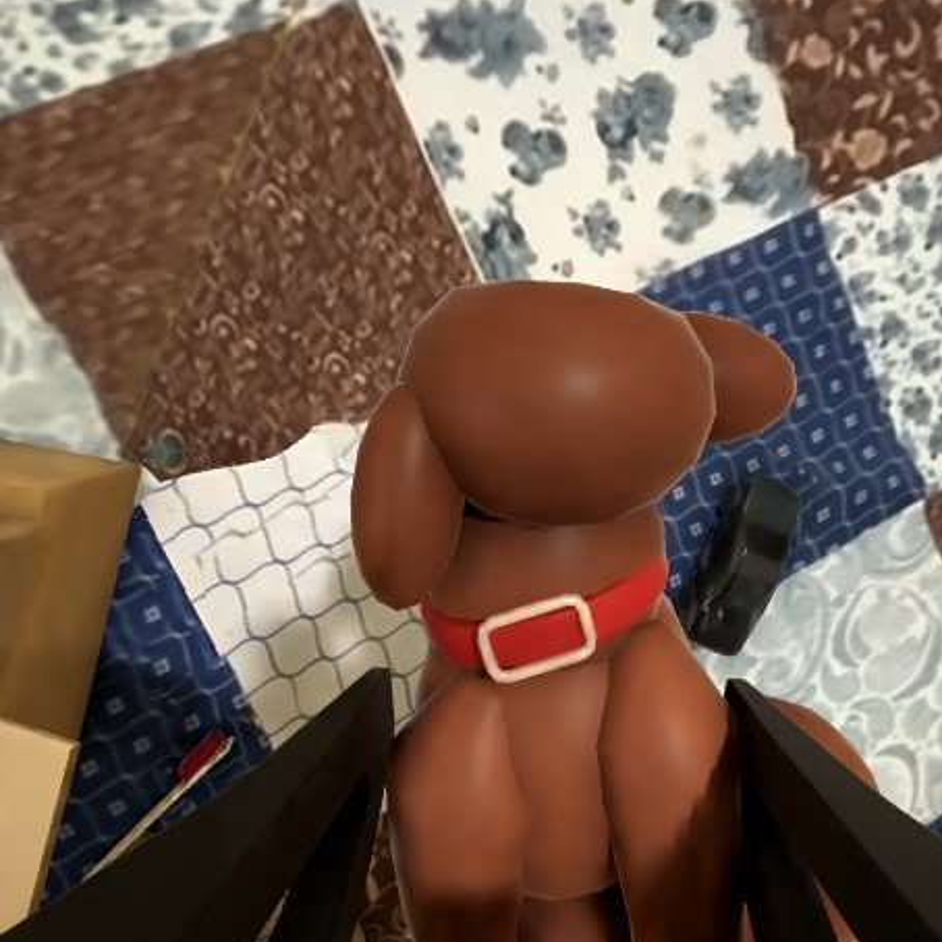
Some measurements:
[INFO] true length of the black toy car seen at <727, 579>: 104 millimetres
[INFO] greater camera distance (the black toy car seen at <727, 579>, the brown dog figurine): the black toy car
